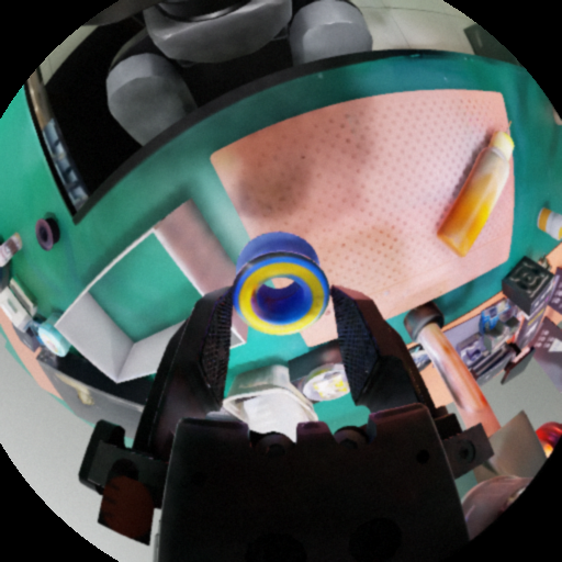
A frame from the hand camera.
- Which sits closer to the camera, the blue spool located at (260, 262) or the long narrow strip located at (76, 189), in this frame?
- the blue spool
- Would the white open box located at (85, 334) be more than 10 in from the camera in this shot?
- nope
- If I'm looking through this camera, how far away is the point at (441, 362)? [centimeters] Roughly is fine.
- roughly 15 cm
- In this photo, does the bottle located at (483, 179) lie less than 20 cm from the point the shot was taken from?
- yep
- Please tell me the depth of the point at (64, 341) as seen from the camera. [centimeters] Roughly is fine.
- roughly 18 cm
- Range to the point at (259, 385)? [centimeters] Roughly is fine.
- roughly 20 cm
